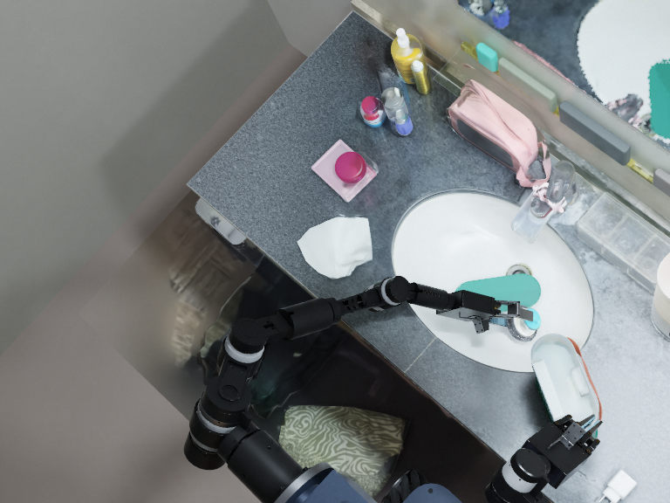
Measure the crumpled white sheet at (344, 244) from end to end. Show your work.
True size ≈ 16.3 cm
Opposite edges: (306, 261), (370, 234)
Apparent size = √((370 - 306)² + (261 - 234)²) = 69 px
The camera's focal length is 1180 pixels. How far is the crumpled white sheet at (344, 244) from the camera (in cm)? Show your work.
Distance = focal length · true size / apparent size = 1180 · 16.3 / 69 = 278.8 cm
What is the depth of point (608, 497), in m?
2.435
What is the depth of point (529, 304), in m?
2.792
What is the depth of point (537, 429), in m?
2.524
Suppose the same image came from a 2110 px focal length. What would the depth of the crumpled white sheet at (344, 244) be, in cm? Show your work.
Distance = focal length · true size / apparent size = 2110 · 16.3 / 69 = 498.4 cm
